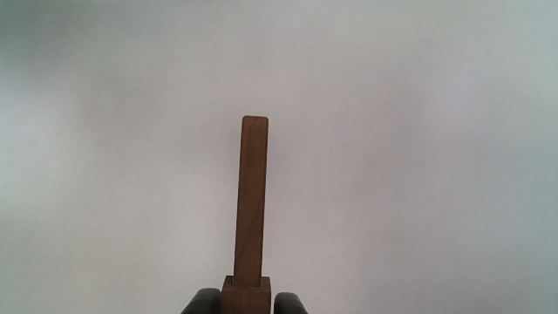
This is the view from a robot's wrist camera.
> Depth comparison between the wedge seen at (235, 293) and the point at (524, 251): which is farther?
point at (524, 251)
> depth from camera for the point at (374, 170)
In cm, please.
15.7
> What's the distance from my viewpoint to the point at (309, 44)? In cm, please.
15.9
> Determine the distance from the wedge seen at (235, 293) to the point at (309, 44). In cm, please.
9.7
> Of the point at (248, 119) and the point at (325, 304), which sits deeper in the scene?
point at (325, 304)
> From the camera, how far is the point at (500, 145)? In cm, please.
15.8
